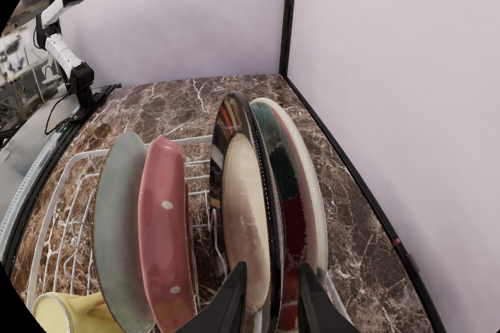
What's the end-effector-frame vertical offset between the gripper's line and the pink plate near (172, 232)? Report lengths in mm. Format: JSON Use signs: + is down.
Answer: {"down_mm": -8}
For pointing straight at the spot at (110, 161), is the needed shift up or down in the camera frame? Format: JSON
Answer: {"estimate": "up"}
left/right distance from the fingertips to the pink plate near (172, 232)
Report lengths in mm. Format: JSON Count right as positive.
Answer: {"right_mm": -55}
